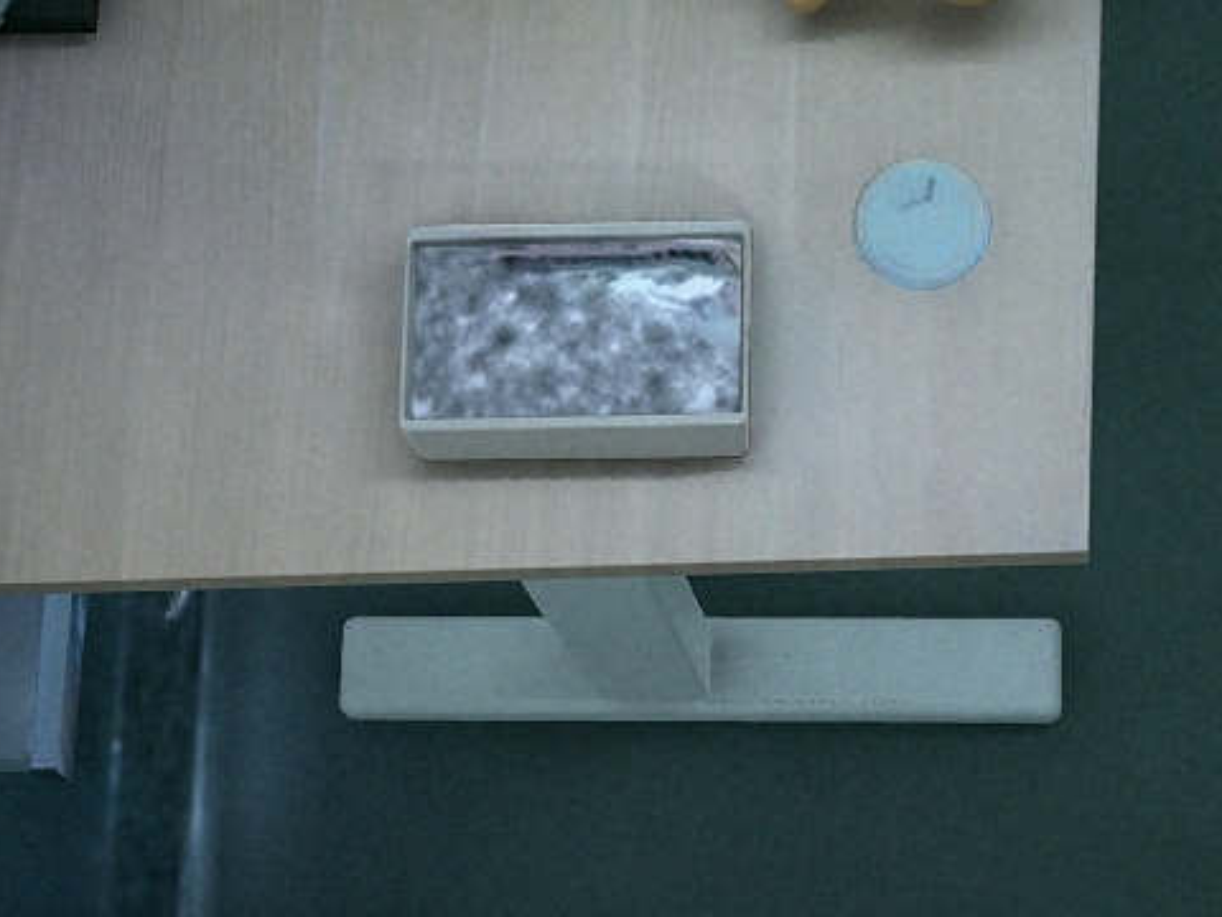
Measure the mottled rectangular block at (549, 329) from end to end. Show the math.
True size ≈ 17.4 cm
Edges: (415, 332), (740, 326)
Size in pixels = √((740 - 415)² + (332 - 326)²) = 325 px
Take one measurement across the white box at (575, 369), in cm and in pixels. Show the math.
True size ≈ 12.7 cm
Edges: (575, 222), (575, 461)
Size in pixels = 461 - 222 = 239 px
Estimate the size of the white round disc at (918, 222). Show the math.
True size ≈ 7.5 cm
Edges: (860, 193), (982, 254)
Size in pixels = √((982 - 860)² + (254 - 193)²) = 136 px
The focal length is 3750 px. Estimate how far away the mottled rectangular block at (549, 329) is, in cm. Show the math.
Depth = focal length · true size / size in pixels = 3750 · 17.4 / 325 = 200.8 cm
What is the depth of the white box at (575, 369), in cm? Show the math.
Depth = focal length · true size / size in pixels = 3750 · 12.7 / 239 = 199.3 cm
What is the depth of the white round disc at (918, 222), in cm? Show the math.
Depth = focal length · true size / size in pixels = 3750 · 7.5 / 136 = 206.8 cm
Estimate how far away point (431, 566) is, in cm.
200.5
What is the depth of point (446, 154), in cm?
206.5
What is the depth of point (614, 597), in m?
2.42
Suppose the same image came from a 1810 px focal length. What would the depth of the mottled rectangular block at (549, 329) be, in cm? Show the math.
Depth = focal length · true size / size in pixels = 1810 · 17.4 / 325 = 96.9 cm
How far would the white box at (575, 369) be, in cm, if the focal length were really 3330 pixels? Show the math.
Depth = focal length · true size / size in pixels = 3330 · 12.7 / 239 = 176.9 cm
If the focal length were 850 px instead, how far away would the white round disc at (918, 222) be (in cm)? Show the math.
Depth = focal length · true size / size in pixels = 850 · 7.5 / 136 = 46.9 cm
